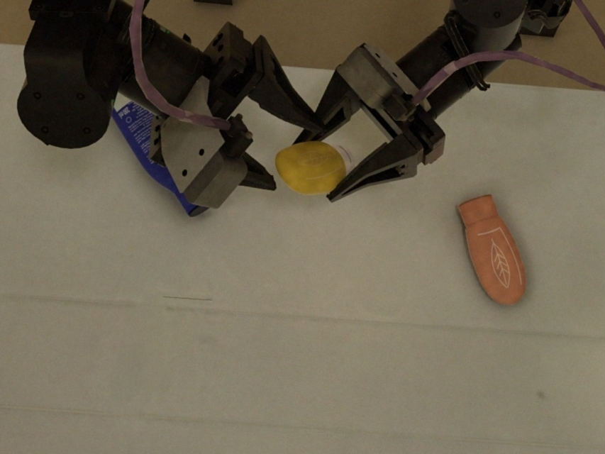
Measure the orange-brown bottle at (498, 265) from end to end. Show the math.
True size ≈ 10.5 cm
Endpoints: (473, 198), (513, 304)
Size in the image = sqrt((513 - 473)^2 + (304 - 198)^2) = 113 px
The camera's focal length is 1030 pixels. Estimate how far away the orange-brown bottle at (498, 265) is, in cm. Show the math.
Distance = focal length * true size / size in the image = 1030 * 10.5 / 113 = 95.7 cm
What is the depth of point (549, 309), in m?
0.963
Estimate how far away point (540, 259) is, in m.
0.977
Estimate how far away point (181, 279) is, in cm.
95.8
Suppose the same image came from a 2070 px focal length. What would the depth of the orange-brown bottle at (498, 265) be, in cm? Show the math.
Distance = focal length * true size / size in the image = 2070 * 10.5 / 113 = 192.3 cm
